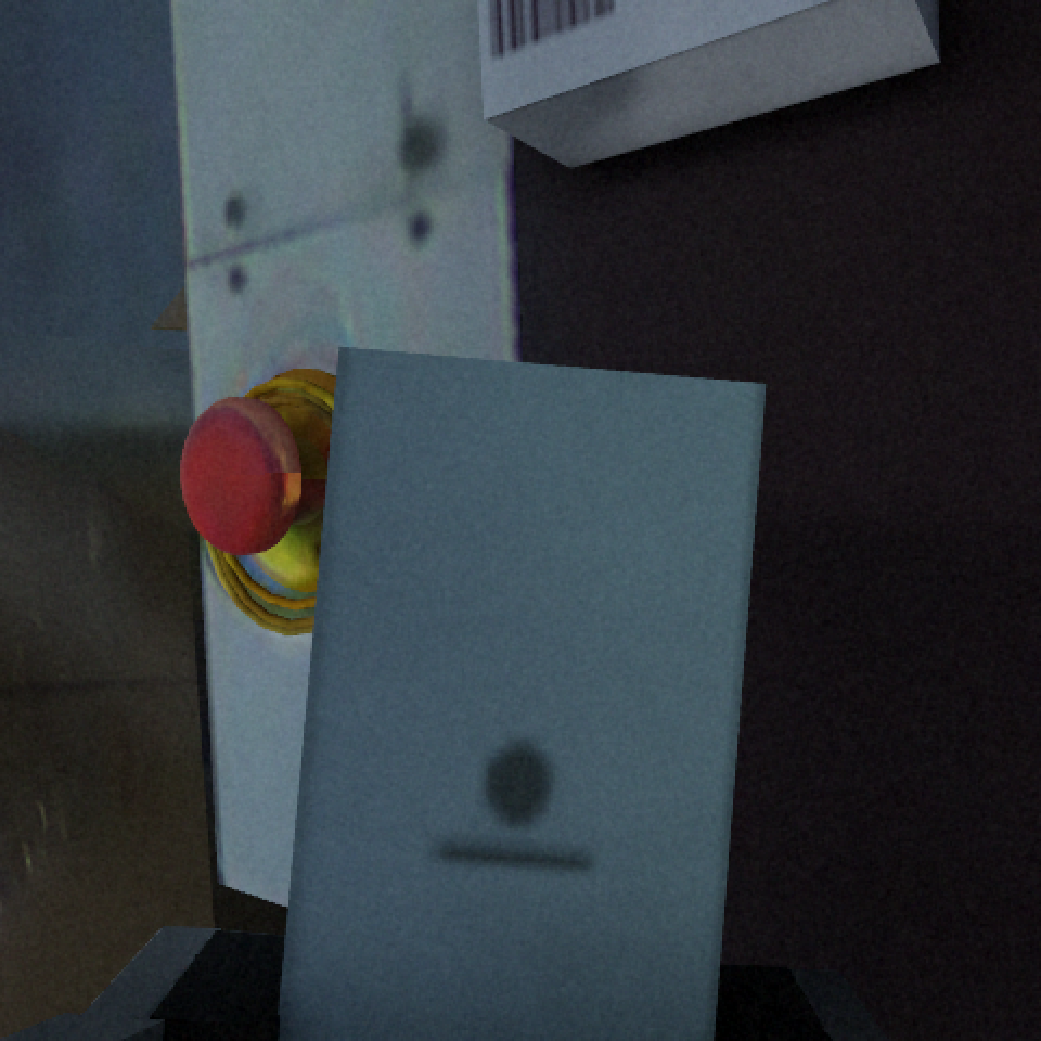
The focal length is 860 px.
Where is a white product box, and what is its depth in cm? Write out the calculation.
Position in the image: (493, 812)
Opposite edges: (308, 693), (739, 729)
Size in pixels = sqrt((739 - 308)^2 + (729 - 693)^2) = 433 px
Real size: about 3.4 cm
Depth = focal length * real size / size in pixels = 860 * 3.4 / 433 = 6.8 cm
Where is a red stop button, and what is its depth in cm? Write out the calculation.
Position in the image: (226, 443)
Opposite edges: (240, 397), (240, 554)
Size in pixels = 554 - 397 = 157 px
Real size: about 4.2 cm
Depth = focal length * real size / size in pixels = 860 * 4.2 / 157 = 23.0 cm
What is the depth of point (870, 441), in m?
0.168
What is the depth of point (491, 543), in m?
0.067
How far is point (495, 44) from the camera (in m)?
0.169
